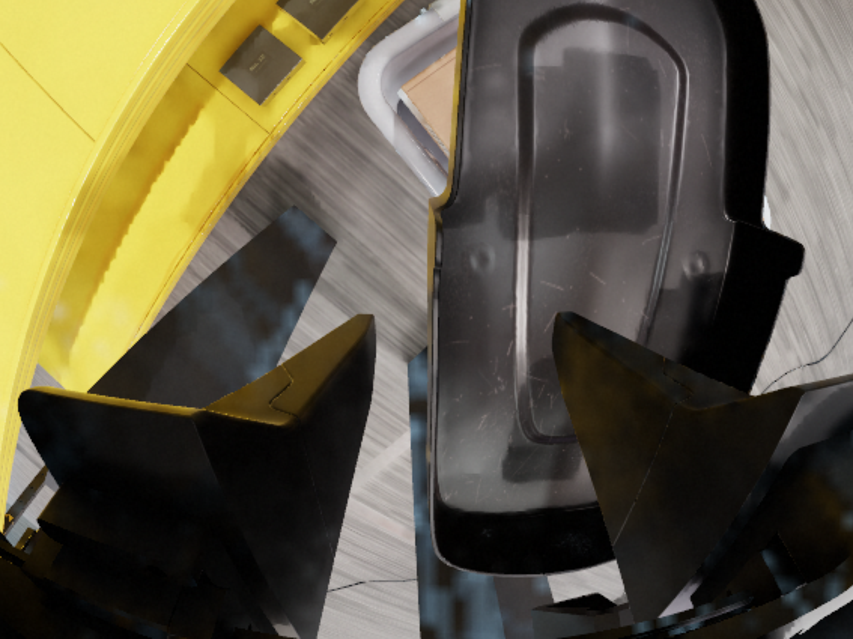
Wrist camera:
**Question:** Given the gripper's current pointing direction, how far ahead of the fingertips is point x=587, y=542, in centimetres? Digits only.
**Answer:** 2.7

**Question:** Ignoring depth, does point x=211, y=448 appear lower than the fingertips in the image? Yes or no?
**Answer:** yes

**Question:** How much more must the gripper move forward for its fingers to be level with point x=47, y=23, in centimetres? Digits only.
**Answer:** 20.1

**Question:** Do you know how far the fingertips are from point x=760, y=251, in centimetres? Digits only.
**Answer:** 13.5

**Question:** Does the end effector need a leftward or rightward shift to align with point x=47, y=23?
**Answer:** left

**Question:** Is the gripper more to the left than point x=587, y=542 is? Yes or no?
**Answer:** yes

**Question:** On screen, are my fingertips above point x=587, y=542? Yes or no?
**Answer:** yes

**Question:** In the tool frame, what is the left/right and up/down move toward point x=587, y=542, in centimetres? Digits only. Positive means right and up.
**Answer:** [7.3, -14.1]

